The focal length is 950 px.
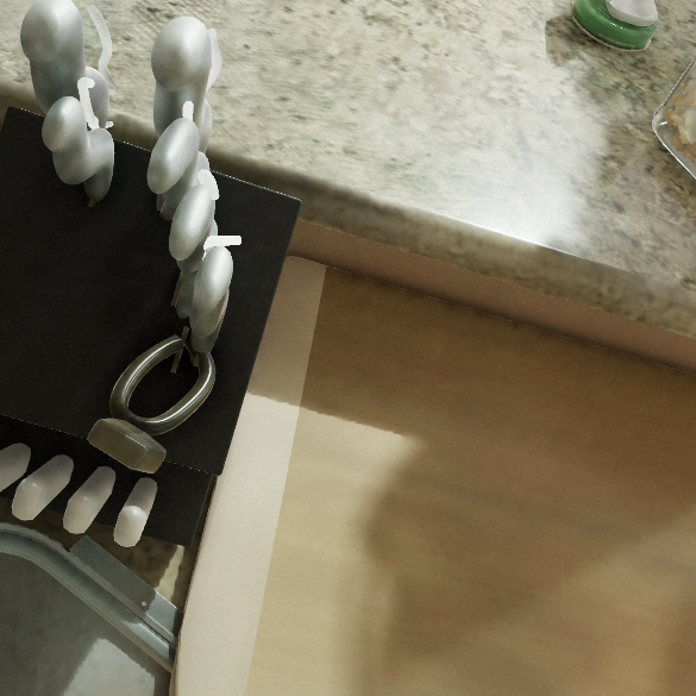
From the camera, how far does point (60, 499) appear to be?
0.48 meters

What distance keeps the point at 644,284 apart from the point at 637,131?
16.3 centimetres

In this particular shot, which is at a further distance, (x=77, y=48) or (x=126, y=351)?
(x=126, y=351)

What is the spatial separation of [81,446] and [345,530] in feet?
0.52

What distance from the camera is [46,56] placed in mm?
294

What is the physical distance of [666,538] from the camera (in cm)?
60.8

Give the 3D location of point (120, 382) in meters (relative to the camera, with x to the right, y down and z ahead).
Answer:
(-0.088, 0.013, 0.367)

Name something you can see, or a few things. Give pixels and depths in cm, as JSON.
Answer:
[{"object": "knife", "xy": [60, 63], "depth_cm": 30.4}, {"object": "oblong block", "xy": [146, 457], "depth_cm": 31.6}, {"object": "whitish handle", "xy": [93, 490], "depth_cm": 41.0}]

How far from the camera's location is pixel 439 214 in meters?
0.59

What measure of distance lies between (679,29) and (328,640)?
0.62 m

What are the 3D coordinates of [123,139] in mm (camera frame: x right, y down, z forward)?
(-133, -123, 561)

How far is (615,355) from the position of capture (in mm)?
696

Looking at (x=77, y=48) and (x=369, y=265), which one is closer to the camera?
(x=77, y=48)

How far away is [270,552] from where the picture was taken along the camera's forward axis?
522 mm

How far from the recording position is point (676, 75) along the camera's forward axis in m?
0.78

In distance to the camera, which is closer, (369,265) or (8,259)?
(8,259)

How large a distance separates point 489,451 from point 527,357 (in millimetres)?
92

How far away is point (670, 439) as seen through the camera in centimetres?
66.1
